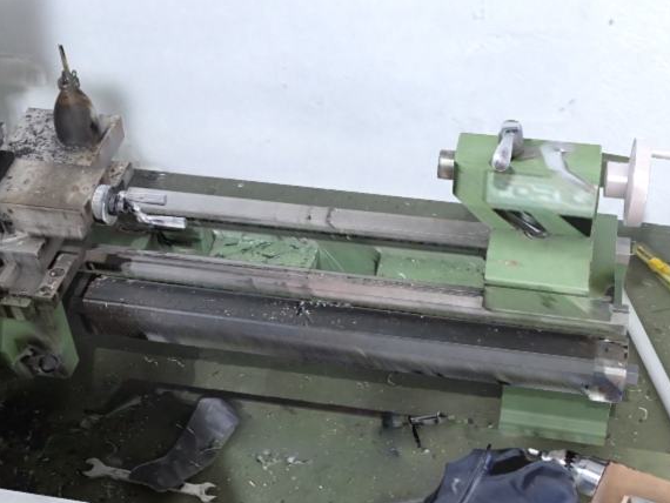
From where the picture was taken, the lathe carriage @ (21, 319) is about 40.7 inches away.
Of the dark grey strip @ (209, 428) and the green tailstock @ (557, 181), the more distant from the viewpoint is the dark grey strip.
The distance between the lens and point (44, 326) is 41.5 inches.
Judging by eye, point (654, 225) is 53.4 inches from the camera.
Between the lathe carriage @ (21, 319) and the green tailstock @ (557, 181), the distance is 20.4 inches.
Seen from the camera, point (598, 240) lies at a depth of 40.8 inches.
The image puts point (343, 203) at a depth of 55.6 inches.
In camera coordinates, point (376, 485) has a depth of 42.4 inches.
